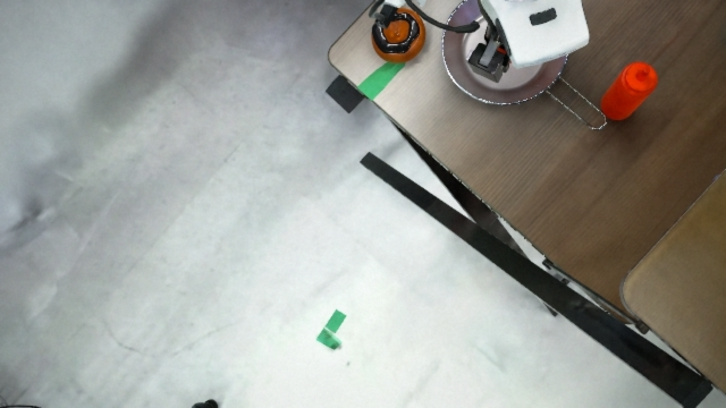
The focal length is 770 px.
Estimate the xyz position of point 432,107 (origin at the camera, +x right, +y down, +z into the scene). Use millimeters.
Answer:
(77, -108, 850)

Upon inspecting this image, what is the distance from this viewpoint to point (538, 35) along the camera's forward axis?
2.016 feet

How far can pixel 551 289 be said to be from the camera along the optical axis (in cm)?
87.2

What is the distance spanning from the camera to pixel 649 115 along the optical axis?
81.3 centimetres

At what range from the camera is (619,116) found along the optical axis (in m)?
0.800

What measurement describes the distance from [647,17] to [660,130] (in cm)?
12.7

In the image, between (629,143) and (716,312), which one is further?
(629,143)

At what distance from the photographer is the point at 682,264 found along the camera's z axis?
66.3cm

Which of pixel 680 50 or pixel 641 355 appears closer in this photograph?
pixel 641 355

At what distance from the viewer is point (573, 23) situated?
612mm

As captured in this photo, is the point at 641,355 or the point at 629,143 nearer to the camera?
the point at 641,355

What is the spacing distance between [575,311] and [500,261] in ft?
0.567

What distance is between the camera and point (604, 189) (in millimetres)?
809

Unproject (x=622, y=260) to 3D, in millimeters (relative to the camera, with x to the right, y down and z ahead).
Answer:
(269, 58, 795)

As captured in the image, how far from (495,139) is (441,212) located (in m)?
0.354

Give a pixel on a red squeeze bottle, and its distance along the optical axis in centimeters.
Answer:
(627, 92), 73.4 centimeters

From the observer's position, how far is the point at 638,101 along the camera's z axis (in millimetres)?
749

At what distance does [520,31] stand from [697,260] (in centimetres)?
25.2
